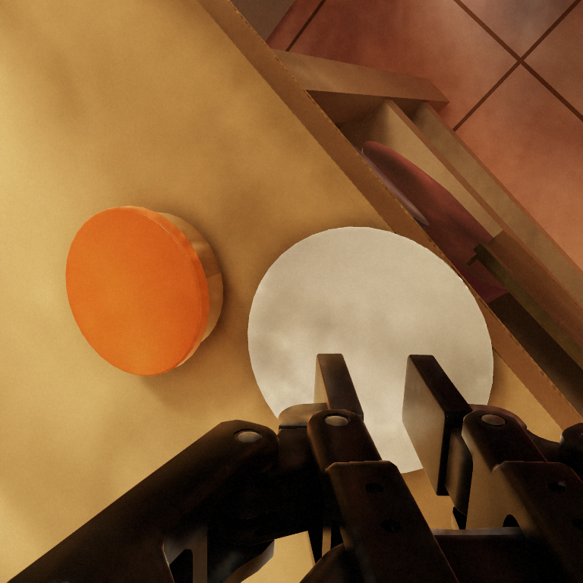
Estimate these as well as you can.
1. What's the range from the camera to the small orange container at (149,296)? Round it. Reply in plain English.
Its depth is about 10 inches.
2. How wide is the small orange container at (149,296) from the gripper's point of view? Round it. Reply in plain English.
roughly 3 inches
